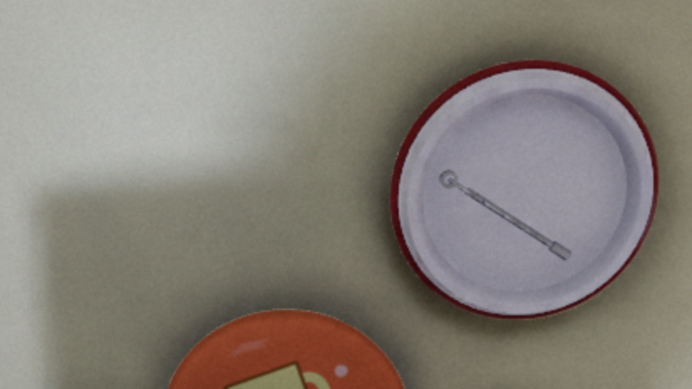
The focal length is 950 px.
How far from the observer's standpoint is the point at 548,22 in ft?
0.580

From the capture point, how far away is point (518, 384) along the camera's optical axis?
19.6cm

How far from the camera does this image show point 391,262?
18.7cm

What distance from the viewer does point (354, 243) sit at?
186 mm

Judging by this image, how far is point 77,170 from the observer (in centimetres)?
17.8

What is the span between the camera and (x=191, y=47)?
0.174 meters

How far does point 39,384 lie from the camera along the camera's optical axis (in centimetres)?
19.0

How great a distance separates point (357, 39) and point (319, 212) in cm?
3.4

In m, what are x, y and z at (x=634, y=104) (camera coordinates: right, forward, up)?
(0.054, 0.182, 0.017)

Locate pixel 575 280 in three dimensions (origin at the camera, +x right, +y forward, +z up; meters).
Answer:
(0.044, 0.183, -0.017)

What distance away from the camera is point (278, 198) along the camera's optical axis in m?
0.182

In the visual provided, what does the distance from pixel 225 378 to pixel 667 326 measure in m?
0.090
